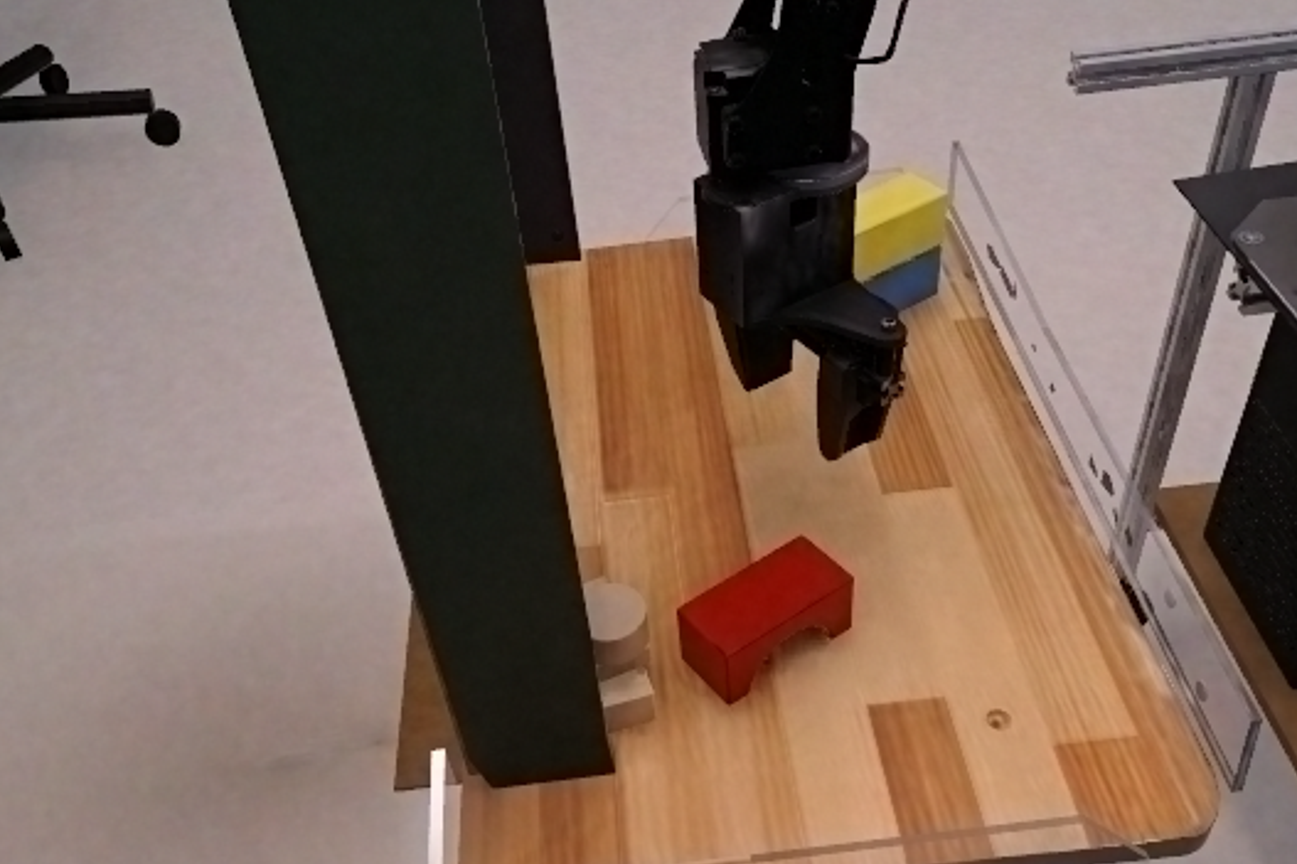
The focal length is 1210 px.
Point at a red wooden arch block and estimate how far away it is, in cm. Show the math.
Pixel: (771, 587)
Edge pixels: (689, 666), (841, 568)
Size in pixels = √((841 − 689)² + (666 − 568)²) = 181 px
True size ≈ 6.7 cm
Depth = focal length × true size / size in pixels = 1210 × 6.7 / 181 = 44.8 cm
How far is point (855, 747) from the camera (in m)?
0.424
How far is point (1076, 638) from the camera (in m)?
0.450
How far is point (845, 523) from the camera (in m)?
0.504
